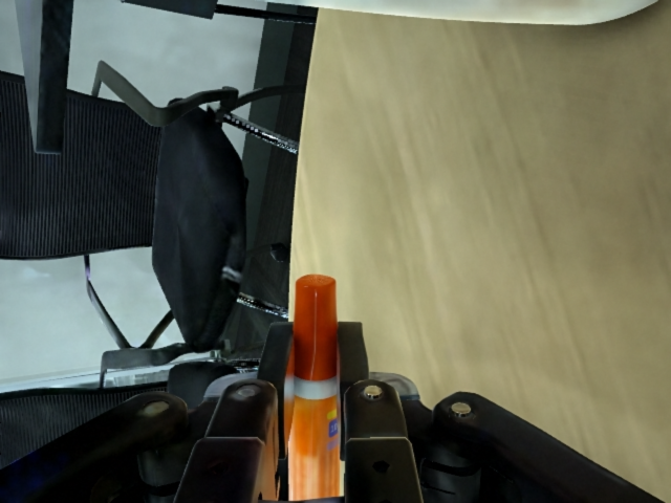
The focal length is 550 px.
Q1. camera to the point at x=287, y=57 distance pls
[A] 69 inches
[B] 33 inches
A1. [A] 69 inches

Q2. Find the distance between the chair seen at x=189, y=222 and the point at x=546, y=495.
[A] 90 inches
[B] 43 inches
[C] 20 inches
A2. [B] 43 inches

Q3. Could you estimate how far the chair seen at x=189, y=222 is from the camera?
[A] 21 inches
[B] 44 inches
A3. [B] 44 inches

Q4. The point at x=668, y=216 closer than 3 inches to the lens?
[A] Yes
[B] No
A4. [B] No

